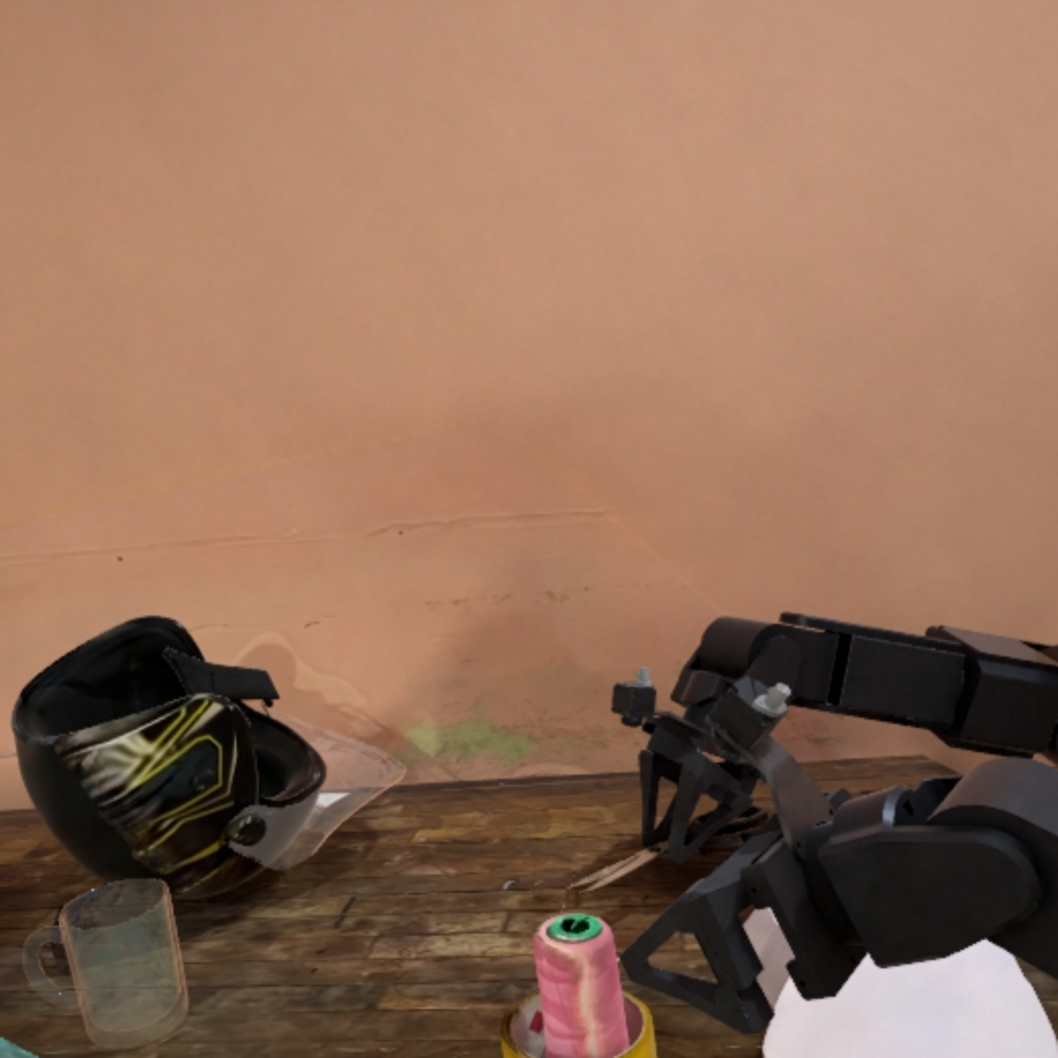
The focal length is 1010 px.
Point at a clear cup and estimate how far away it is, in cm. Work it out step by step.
Location: (119, 1010)
Endpoints: (89, 891), (118, 1047)
Size in the image = sqrt((118 - 89)^2 + (1047 - 891)^2) = 159 px
Real size: about 11.6 cm
Depth = focal length * real size / size in the image = 1010 * 11.6 / 159 = 73.7 cm
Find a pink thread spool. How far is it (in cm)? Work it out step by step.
Location: (588, 961)
Endpoints: (540, 993), (619, 984)
Size in the image = sqrt((619 - 540)^2 + (993 - 984)^2) = 80 px
Real size: about 4.7 cm
Depth = focal length * real size / size in the image = 1010 * 4.7 / 80 = 59.3 cm
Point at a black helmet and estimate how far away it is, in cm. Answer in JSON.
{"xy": [137, 773], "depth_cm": 81.3}
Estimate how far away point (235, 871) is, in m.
0.894
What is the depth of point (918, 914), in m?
0.420
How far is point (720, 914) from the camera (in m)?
0.448
